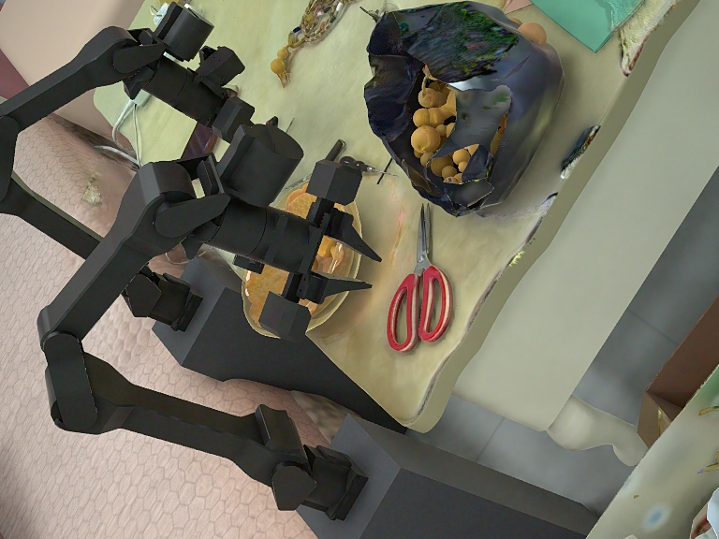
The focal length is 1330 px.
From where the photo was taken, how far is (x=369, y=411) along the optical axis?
221.9cm

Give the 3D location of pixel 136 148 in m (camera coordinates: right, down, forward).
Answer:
(-0.403, -0.219, 2.403)

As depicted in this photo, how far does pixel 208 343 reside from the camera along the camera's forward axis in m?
2.029

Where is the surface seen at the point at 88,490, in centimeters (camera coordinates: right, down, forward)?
(-44.5, 36.4, 218.7)

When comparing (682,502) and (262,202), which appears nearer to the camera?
(262,202)

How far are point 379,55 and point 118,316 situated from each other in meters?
0.923

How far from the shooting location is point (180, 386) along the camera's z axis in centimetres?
211.7

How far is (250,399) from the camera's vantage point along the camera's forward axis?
202.4 cm

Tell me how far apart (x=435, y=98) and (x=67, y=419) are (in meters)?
0.619

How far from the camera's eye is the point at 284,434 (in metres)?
1.511

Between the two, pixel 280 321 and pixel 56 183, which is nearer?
pixel 280 321

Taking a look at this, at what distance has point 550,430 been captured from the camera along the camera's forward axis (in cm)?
177.2

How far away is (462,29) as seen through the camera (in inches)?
61.42

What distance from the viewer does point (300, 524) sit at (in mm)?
1766

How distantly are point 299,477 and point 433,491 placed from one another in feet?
0.572

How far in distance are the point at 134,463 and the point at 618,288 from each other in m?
0.852

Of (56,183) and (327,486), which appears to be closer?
(327,486)
